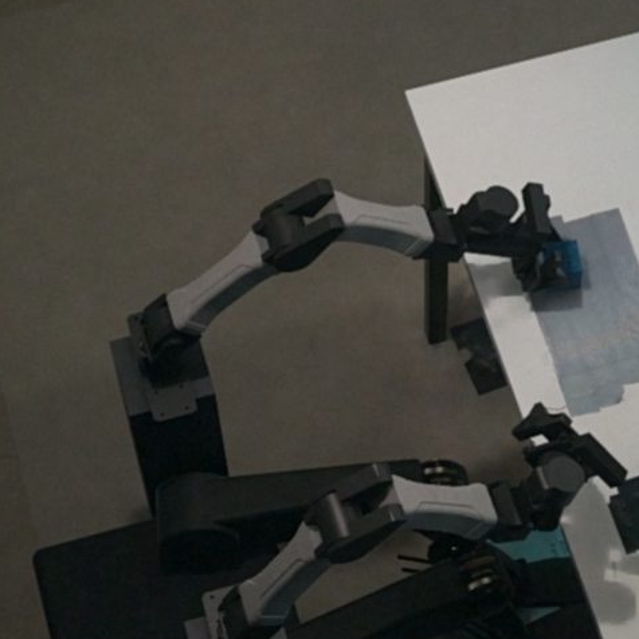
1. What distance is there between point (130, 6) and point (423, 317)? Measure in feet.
3.3 feet
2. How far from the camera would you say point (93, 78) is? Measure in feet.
16.2 feet
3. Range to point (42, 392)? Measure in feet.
15.0 feet
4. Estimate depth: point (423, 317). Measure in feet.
15.2 feet
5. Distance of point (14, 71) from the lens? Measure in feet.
16.3 feet
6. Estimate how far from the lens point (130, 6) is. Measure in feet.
16.5 feet
